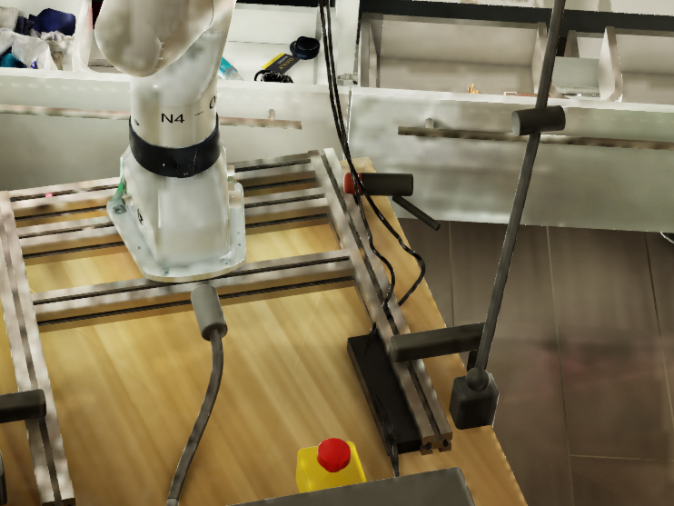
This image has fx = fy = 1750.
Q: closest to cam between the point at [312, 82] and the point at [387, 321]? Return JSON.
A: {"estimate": "point at [387, 321]"}
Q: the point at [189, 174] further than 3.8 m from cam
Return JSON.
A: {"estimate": false}
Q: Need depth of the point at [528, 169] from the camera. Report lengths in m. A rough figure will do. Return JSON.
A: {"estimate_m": 2.1}
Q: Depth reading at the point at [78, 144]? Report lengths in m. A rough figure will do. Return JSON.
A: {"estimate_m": 2.6}
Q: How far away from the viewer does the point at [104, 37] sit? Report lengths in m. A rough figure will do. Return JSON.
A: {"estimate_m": 2.0}
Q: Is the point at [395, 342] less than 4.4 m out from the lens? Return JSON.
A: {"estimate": true}
